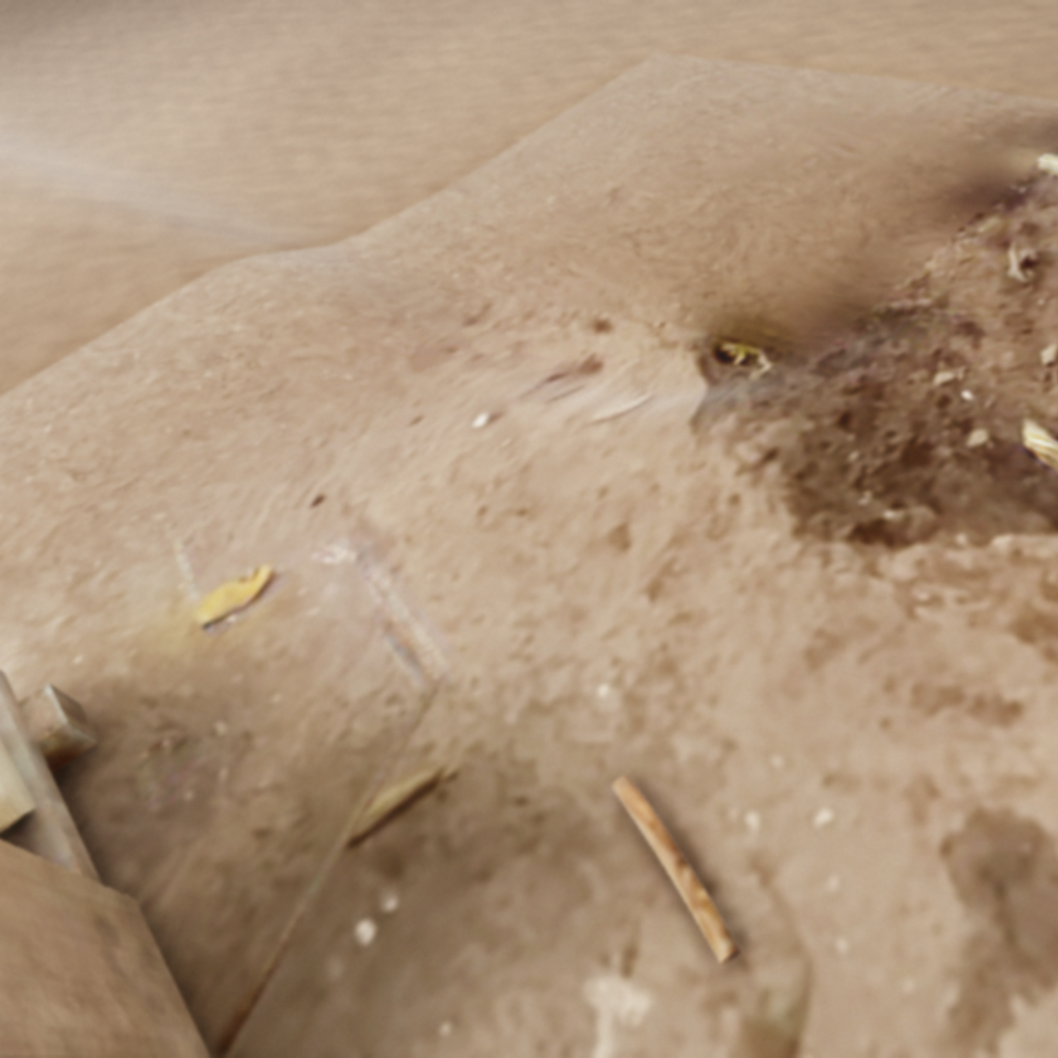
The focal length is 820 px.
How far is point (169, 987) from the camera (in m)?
0.327
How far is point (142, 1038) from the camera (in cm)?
28.3
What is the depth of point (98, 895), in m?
0.325
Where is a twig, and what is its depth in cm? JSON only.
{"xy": [726, 952], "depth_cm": 30.7}
